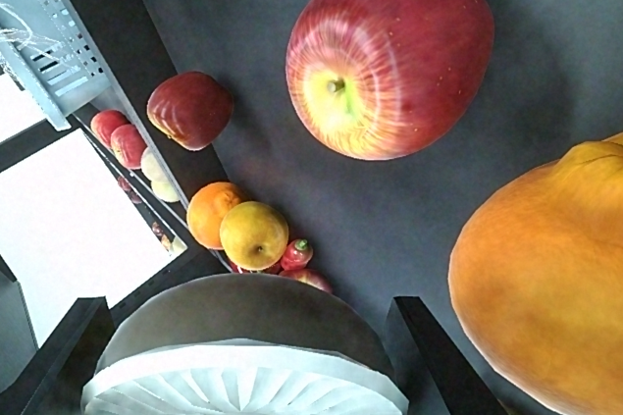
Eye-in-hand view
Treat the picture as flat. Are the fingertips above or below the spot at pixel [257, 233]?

below

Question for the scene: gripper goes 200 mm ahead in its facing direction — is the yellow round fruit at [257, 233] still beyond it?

yes

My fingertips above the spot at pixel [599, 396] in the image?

yes

